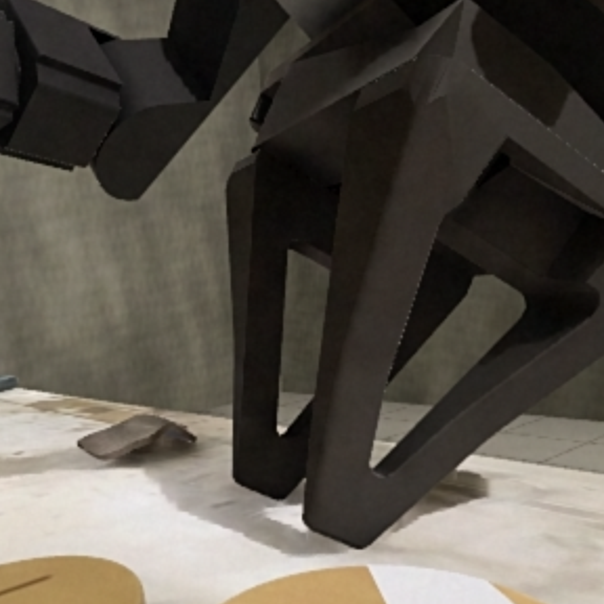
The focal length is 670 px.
From where the picture was taken, the surface at (401,561) is about 12.3 cm away.
The surface at (493,221) and the surface at (206,110) are 50.8 cm apart.
Taking depth into account, the surface at (401,561) and the surface at (164,567) are 4.5 cm apart.
